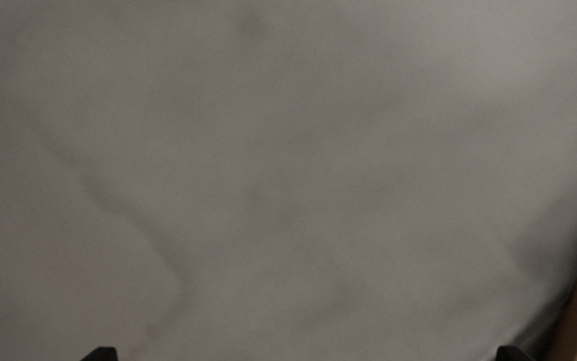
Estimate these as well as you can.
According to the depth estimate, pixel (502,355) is 10cm from the camera.
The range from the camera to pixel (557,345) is 23cm.
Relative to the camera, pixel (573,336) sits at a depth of 22cm.
